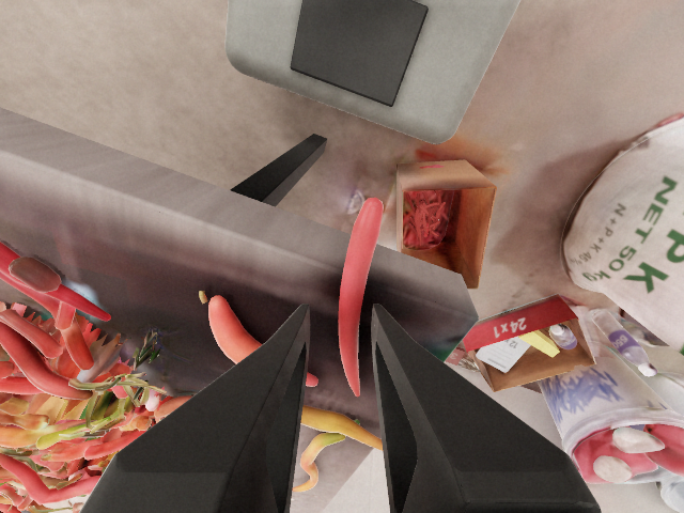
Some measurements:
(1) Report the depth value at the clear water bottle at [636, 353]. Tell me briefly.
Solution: Approximately 78.0 centimetres.
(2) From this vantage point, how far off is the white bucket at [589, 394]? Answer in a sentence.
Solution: The depth is 84.8 centimetres.
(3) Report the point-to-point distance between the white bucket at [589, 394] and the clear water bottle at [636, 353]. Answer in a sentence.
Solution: My estimate is 17.5 centimetres.
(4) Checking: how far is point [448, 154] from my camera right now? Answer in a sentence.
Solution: The camera is 75.0 centimetres from point [448, 154].
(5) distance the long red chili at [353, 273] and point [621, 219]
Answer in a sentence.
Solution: It comes to 75.1 centimetres.
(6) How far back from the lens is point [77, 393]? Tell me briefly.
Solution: Estimated at 13.6 centimetres.
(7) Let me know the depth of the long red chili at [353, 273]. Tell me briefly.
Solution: Depth: 10.2 centimetres.
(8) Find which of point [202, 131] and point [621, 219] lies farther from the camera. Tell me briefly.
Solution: Looks like point [202, 131].
